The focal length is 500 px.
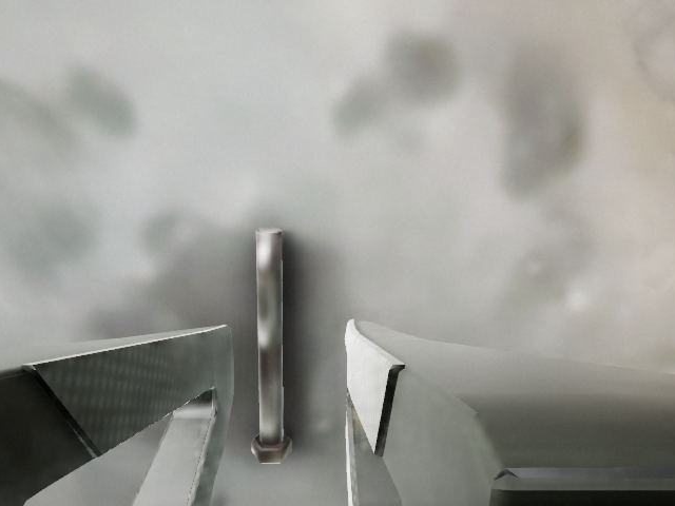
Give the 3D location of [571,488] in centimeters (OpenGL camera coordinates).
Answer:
(0.8, -0.8, -1.8)

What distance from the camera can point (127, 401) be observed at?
0.05m

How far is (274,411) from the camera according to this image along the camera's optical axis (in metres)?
0.11

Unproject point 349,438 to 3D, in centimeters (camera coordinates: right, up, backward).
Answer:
(0.2, -3.0, -8.0)

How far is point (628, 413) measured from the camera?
21 millimetres

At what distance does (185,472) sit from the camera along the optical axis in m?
0.07

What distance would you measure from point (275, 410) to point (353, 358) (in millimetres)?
52

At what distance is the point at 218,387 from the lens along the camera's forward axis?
84mm

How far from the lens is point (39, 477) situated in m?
0.04

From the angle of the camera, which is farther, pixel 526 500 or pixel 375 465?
pixel 375 465

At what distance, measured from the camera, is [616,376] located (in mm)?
31

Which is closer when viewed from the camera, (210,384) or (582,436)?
(582,436)

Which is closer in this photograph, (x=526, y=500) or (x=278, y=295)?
(x=526, y=500)

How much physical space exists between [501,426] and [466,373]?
12 mm

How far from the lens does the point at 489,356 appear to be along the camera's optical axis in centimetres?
4.2

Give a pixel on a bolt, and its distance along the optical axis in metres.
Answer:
(270, 441), 0.112 metres

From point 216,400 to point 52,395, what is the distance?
0.05 metres

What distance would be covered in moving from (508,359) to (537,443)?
2.1 centimetres
